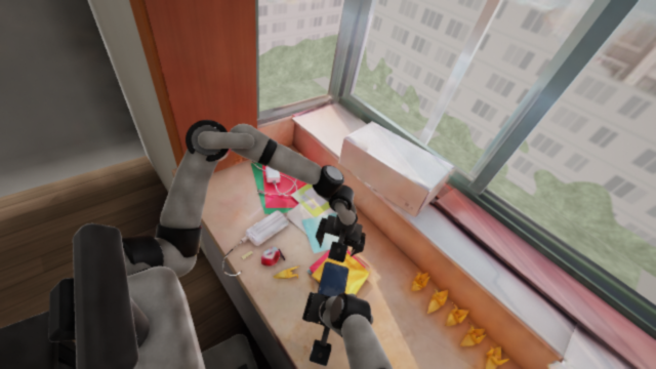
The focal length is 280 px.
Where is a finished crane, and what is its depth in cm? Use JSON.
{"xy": [440, 300], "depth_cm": 93.3}
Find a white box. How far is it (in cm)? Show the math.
Pixel: (415, 167)
Opposite edges: (345, 137), (437, 194)
Size in the image = sqrt((437 - 345)^2 + (194 - 137)^2) = 108 px
Actual size: about 37.5 cm
Distance = focal length * actual size / size in the image = 280 * 37.5 / 108 = 97.2 cm
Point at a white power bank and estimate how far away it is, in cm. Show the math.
Pixel: (257, 236)
Opposite edges: (250, 239), (284, 215)
Size in the image = sqrt((284 - 250)^2 + (239 - 215)^2) = 42 px
Actual size: about 15.3 cm
Distance = focal length * actual size / size in the image = 280 * 15.3 / 42 = 102.0 cm
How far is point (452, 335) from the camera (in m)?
0.885
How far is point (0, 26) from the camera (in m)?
1.335
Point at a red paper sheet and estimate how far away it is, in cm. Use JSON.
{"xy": [277, 200], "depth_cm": 113.6}
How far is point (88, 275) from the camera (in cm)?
29.6
